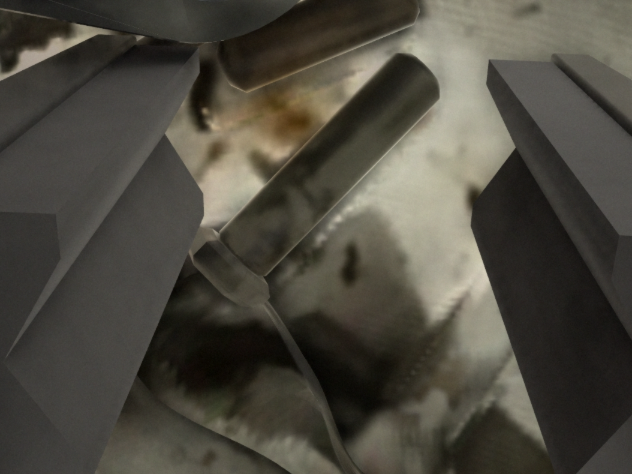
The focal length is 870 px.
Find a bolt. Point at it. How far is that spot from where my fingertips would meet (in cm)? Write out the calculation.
Where the fingertips would meet: at (340, 141), depth ≈ 10.7 cm
Bolt: at (376, 113), depth ≈ 12.1 cm
Ahead = object depth - fingertip depth = 12.1 - 10.7 = 1.4 cm
Right of the fingertips ≈ 0.5 cm
Down from the fingertips ≈ -0.6 cm
Distance = sqrt(ahead^2 + right^2 + down^2) = sqrt(1.4^2 + 0.5^2 + (-0.6)^2) = 1.6 cm
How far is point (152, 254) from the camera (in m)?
0.087
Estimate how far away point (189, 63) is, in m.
0.097
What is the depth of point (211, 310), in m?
0.126
